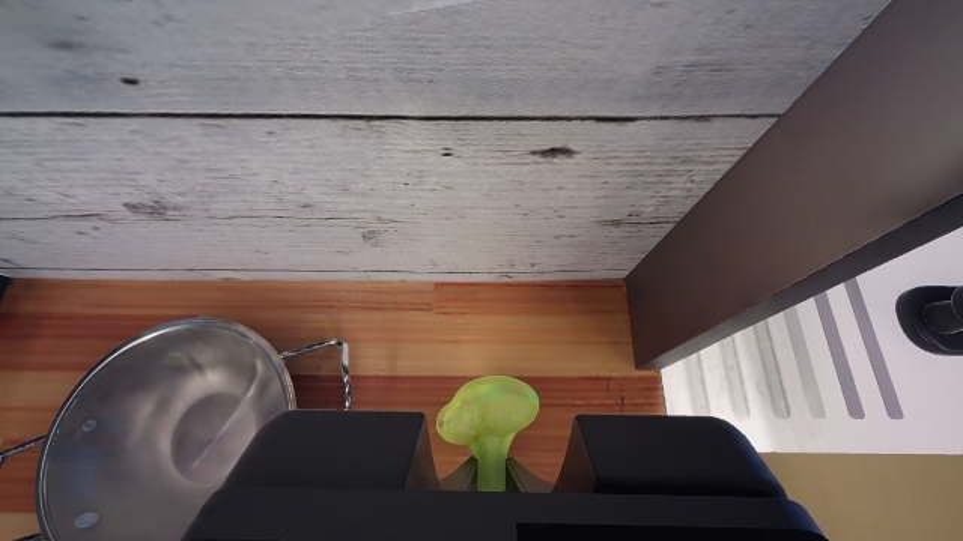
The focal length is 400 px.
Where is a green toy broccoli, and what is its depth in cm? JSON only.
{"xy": [489, 439], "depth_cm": 14.1}
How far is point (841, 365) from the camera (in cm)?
19.5
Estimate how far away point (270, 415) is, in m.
0.18
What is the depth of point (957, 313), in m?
0.18
